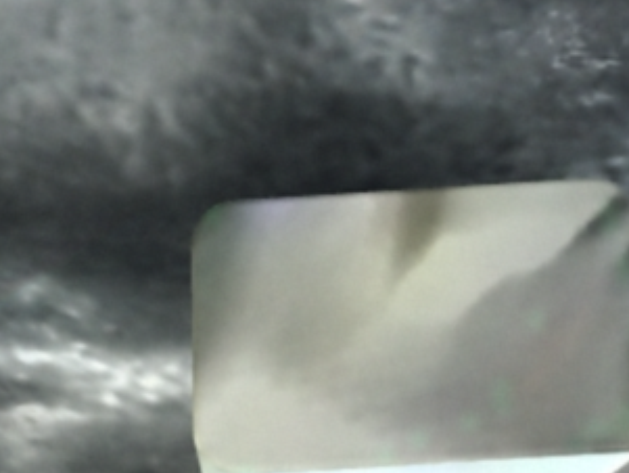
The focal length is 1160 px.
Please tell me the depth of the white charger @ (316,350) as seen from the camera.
9.2 centimeters.
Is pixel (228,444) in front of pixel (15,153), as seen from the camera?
Yes.
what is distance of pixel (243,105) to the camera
10.9 centimeters.
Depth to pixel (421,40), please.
10.3 centimeters.
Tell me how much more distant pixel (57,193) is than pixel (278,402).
2.5 centimeters.
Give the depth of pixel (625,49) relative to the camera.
10.1 centimeters.
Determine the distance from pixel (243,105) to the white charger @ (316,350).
2.8 centimeters.
